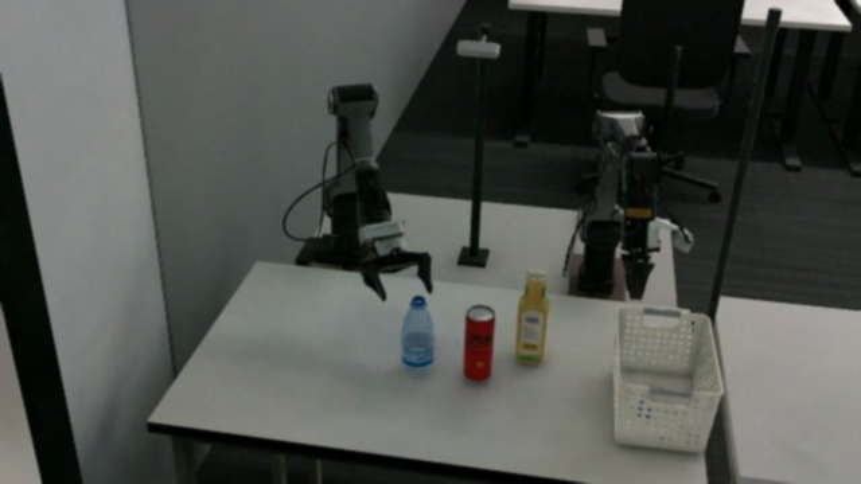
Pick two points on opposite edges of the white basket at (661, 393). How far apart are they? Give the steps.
Actual span ≈ 19.3 cm
Edge pixels: (613, 377), (722, 382)
Span in pixels = √((722 − 613)² + (382 − 377)²) = 109 px
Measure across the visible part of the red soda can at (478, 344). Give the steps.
Actual span ≈ 15.2 cm
Edge pixels: (477, 383), (480, 305)
Span in pixels = √((480 − 477)² + (383 − 305)²) = 78 px
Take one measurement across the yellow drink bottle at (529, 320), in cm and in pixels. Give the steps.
Actual span ≈ 6.3 cm
Edge pixels: (516, 319), (548, 322)
Span in pixels = √((548 − 516)² + (322 − 319)²) = 32 px
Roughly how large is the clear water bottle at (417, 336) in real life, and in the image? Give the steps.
Actual span ≈ 15.9 cm
Edge pixels: (417, 295), (417, 375)
Span in pixels = 375 − 295 = 80 px
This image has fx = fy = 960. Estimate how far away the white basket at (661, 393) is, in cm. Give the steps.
Depth = focal length × actual span ÷ span in pixels = 960 × 19.3 ÷ 109 = 170.0 cm
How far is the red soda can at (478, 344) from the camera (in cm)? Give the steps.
Depth = focal length × actual span ÷ span in pixels = 960 × 15.2 ÷ 78 = 187.1 cm
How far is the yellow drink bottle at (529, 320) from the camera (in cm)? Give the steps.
Depth = focal length × actual span ÷ span in pixels = 960 × 6.3 ÷ 32 = 189.0 cm
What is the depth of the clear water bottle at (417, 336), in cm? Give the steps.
Depth = focal length × actual span ÷ span in pixels = 960 × 15.9 ÷ 80 = 190.8 cm
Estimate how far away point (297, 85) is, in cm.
326.5
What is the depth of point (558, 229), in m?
2.529
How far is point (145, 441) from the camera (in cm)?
212.3
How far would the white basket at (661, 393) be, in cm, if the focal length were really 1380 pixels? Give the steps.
Depth = focal length × actual span ÷ span in pixels = 1380 × 19.3 ÷ 109 = 244.3 cm
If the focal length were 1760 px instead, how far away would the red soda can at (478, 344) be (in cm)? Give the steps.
Depth = focal length × actual span ÷ span in pixels = 1760 × 15.2 ÷ 78 = 343.0 cm
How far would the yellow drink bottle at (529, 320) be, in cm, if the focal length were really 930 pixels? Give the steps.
Depth = focal length × actual span ÷ span in pixels = 930 × 6.3 ÷ 32 = 183.1 cm
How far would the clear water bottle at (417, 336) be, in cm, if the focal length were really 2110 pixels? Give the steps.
Depth = focal length × actual span ÷ span in pixels = 2110 × 15.9 ÷ 80 = 419.4 cm
